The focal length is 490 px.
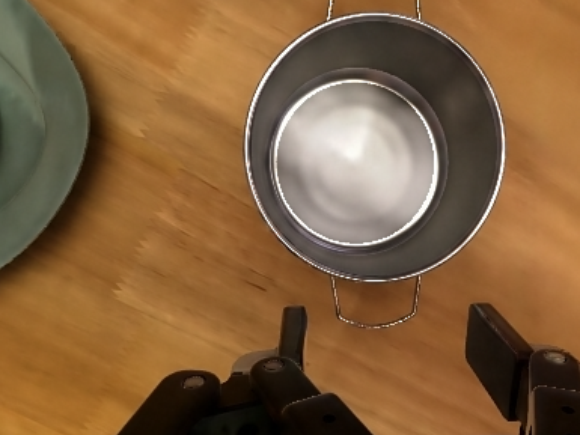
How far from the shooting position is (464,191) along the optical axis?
0.21 metres

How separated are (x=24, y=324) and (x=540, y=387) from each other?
0.785 feet

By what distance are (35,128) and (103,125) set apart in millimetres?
30

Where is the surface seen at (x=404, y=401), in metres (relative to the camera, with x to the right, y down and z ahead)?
(0.061, 0.097, 0.249)

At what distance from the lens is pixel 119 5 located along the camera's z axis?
24.6cm

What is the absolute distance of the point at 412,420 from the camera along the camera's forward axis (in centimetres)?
24.9

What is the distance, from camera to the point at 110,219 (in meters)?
0.25

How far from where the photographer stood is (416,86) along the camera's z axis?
232 millimetres

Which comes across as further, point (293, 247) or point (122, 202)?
point (122, 202)

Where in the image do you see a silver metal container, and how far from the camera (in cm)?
(387, 187), 24.3 cm

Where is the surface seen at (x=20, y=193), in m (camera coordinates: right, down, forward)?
(-0.121, -0.010, 0.238)

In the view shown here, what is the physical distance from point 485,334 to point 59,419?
0.712ft

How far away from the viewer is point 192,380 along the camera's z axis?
113 millimetres

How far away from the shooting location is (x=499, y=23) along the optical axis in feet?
0.79

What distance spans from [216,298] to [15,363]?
0.339ft

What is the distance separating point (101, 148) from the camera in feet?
0.81

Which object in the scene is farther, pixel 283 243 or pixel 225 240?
pixel 225 240
